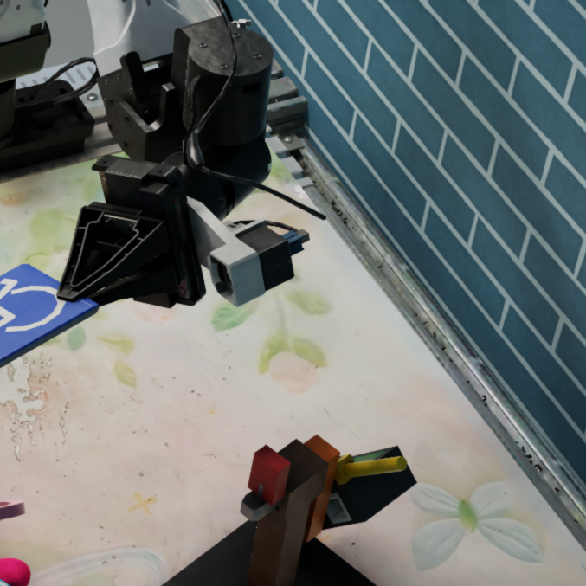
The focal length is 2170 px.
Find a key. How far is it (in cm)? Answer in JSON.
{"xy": [273, 471], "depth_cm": 141.4}
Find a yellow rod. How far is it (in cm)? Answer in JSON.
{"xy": [376, 466], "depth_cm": 145.2}
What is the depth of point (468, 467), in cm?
168.1
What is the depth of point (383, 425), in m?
1.70
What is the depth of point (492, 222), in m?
1.74
